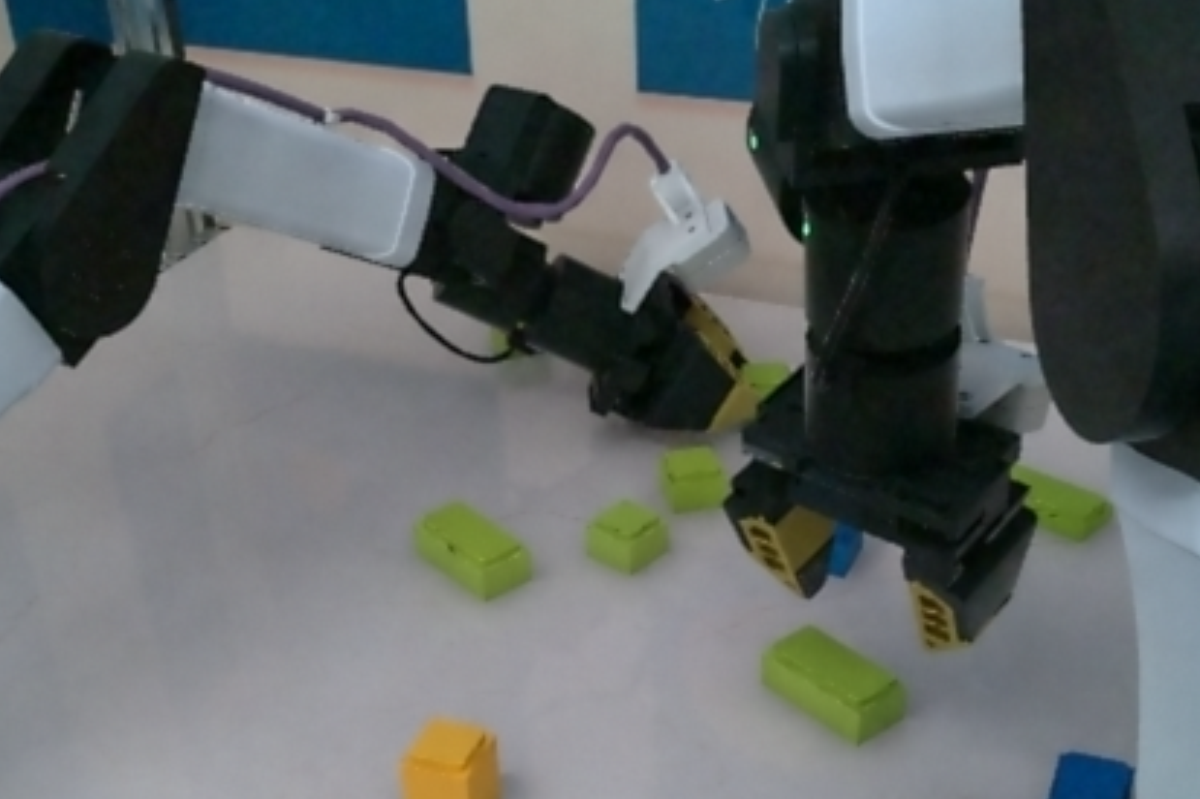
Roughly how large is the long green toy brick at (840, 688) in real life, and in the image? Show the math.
True size ≈ 6.8 cm
Endpoints: (773, 644), (894, 723)
Size in the image = √((894 - 773)² + (723 - 644)²) = 145 px
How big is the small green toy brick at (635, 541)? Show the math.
True size ≈ 4.2 cm
Endpoints: (593, 520), (661, 554)
Size in the image = √((661 - 593)² + (554 - 520)²) = 76 px
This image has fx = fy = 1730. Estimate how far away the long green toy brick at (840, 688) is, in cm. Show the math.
Distance = focal length · true size / size in the image = 1730 · 6.8 / 145 = 81.1 cm
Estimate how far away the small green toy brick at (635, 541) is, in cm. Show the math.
Distance = focal length · true size / size in the image = 1730 · 4.2 / 76 = 95.6 cm
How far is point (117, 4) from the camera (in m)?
1.27
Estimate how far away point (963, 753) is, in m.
0.78
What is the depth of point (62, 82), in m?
0.77
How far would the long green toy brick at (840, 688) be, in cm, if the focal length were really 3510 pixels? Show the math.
Distance = focal length · true size / size in the image = 3510 · 6.8 / 145 = 164.6 cm
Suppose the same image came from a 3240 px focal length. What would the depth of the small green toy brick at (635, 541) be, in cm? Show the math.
Distance = focal length · true size / size in the image = 3240 · 4.2 / 76 = 179.1 cm
